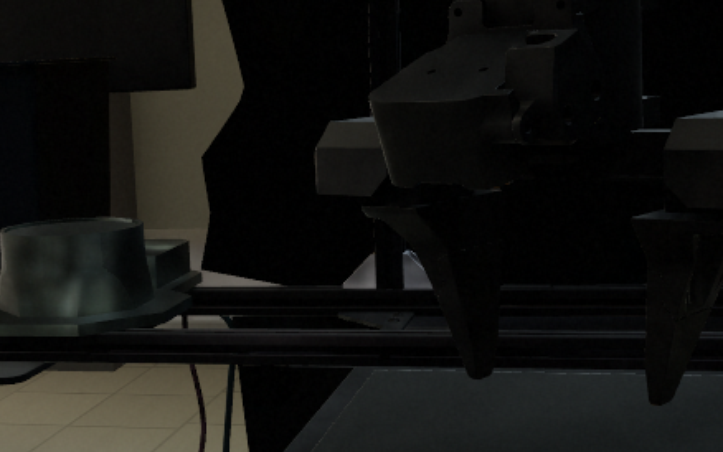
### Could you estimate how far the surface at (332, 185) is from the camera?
54.2cm

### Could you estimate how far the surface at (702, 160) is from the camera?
44.9cm

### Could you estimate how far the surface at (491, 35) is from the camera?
48.6cm

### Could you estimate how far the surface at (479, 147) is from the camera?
44.1cm

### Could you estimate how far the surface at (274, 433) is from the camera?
113.8cm

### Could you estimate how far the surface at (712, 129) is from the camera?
45.2cm

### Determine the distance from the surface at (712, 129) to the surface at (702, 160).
1.1cm

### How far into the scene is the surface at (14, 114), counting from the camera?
151.1cm

